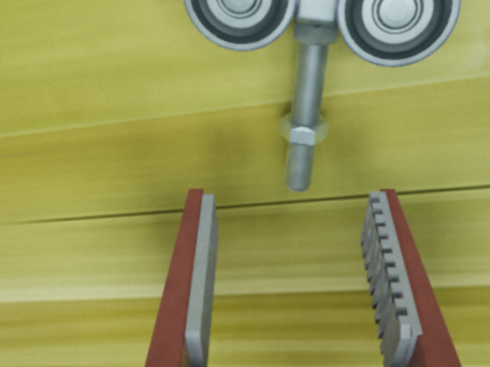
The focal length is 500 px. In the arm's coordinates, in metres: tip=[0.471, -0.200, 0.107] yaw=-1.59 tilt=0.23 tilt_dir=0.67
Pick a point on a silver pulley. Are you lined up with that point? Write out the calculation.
Silver pulley: at (385, 4)
Where the gripper would land: (305, 129)
Error right in the image ≈ 0.021 m
Error up in the image ≈ 0.048 m
Image right, in the arm's axes = (cos(yaw), sin(yaw)) = (cos(-1.59), sin(-1.59)) = (-0.019, -1.000)
Image up, in the arm's axes = (-sin(yaw), cos(yaw)) = (1.000, -0.019)
Move = error right × image right + error up × image up = 0.021 × (-0.019, -1.000) + 0.048 × (1.000, -0.019) = (0.048, -0.022) m
New position = tip + move = (0.471, -0.200) + (0.048, -0.022) = (0.519, -0.222) m
Length of the move = √(0.048² + (-0.022)²) = 0.053 m
Lined up (within 0.02 m)? 0.053 ≥ 0.02, so no
